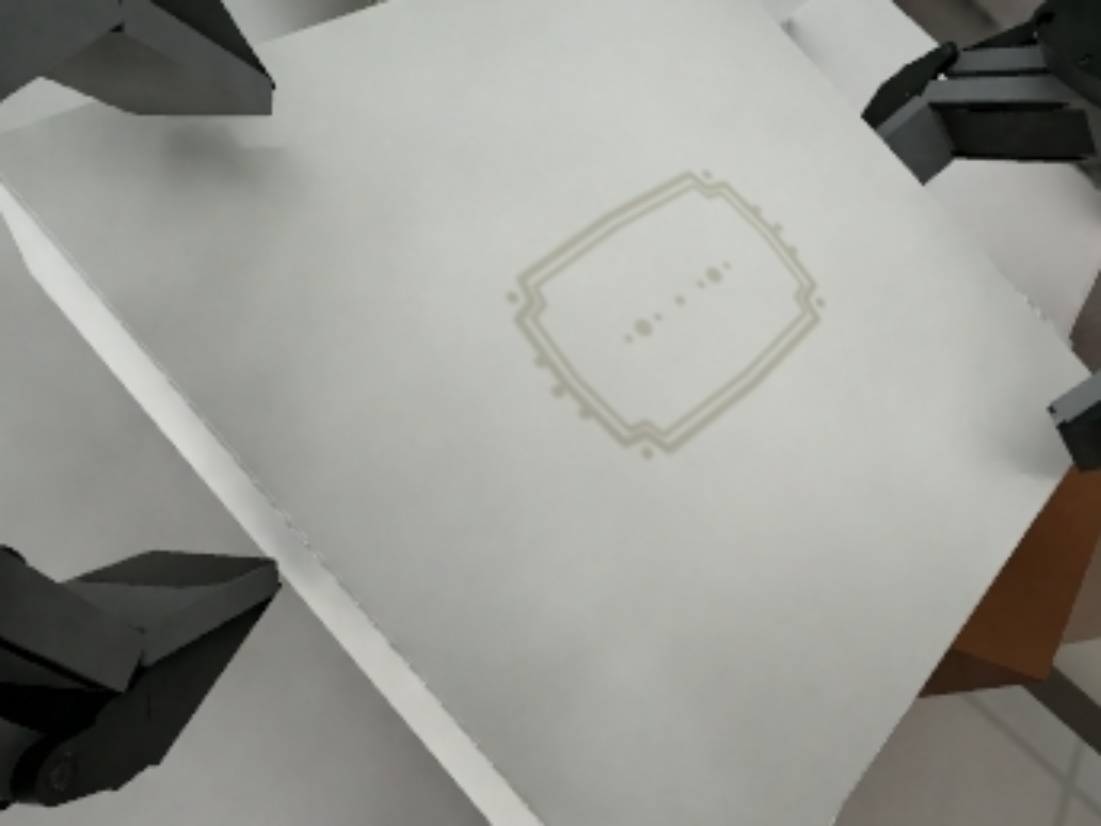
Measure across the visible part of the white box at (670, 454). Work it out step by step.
Physical size: about 19.3 cm
Opposite edges: (311, 26), (895, 723)
Apparent size = sqrt((895 - 311)^2 + (723 - 26)^2) = 909 px
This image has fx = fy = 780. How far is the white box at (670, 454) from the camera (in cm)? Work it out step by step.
Distance = focal length * physical size / apparent size = 780 * 19.3 / 909 = 16.6 cm
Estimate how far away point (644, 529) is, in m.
0.15
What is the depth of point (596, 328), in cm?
16.8
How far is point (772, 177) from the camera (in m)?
0.20
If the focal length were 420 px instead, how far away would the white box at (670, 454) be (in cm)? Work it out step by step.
Distance = focal length * physical size / apparent size = 420 * 19.3 / 909 = 8.9 cm
